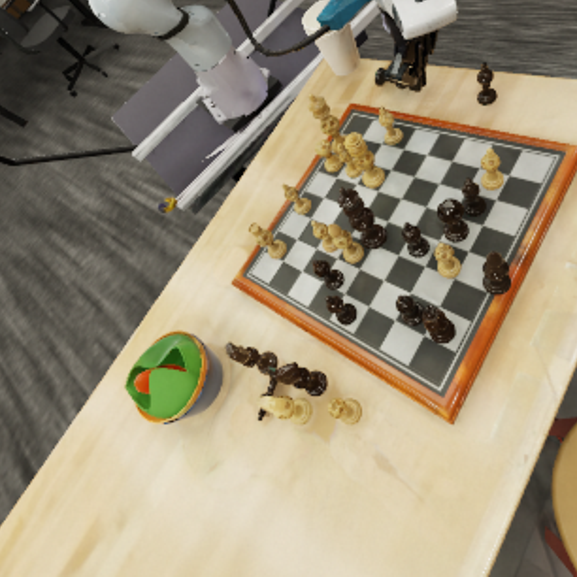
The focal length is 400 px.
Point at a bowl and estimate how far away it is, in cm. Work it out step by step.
Location: (180, 387)
Opposite edges: (137, 406), (197, 346)
Apparent size = sqrt((197 - 137)^2 + (406 - 346)^2) = 85 px
Real size ≈ 11.8 cm
Depth = focal length * real size / apparent size = 400 * 11.8 / 85 = 55.5 cm
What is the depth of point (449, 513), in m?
0.408
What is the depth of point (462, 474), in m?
0.418
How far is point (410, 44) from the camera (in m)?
0.554
